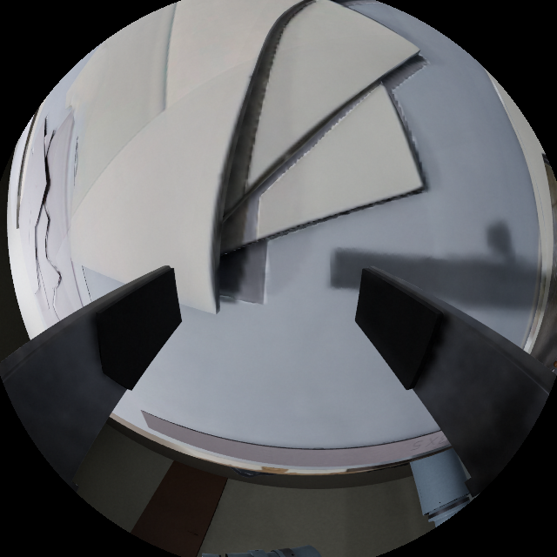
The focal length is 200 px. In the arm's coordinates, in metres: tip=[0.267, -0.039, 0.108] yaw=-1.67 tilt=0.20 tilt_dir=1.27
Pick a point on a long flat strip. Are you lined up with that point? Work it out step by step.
Long flat strip: at (323, 460)
Spot straight below the gripper: (287, 267)
Error right in the picture ~ 0.065 m
Error up in the picture ~ -0.281 m
Picture right, in the arm's axes = (cos(yaw), sin(yaw)) = (cos(-1.67), sin(-1.67)) = (-0.099, -0.995)
Picture up, in the arm's axes = (-sin(yaw), cos(yaw)) = (0.995, -0.099)
Move = error right * picture right + error up * picture up = 0.065 * (-0.099, -0.995) + (-0.281) * (0.995, -0.099) = (-0.286, -0.037) m
Goal = tip + move = (0.267, -0.039) + (-0.286, -0.037) = (-0.019, -0.076) m
Distance to move = sqrt((-0.286)**2 + (-0.037)**2) = 0.288 m
Lined up (within 0.02 m)? 0.288 >= 0.02, so no
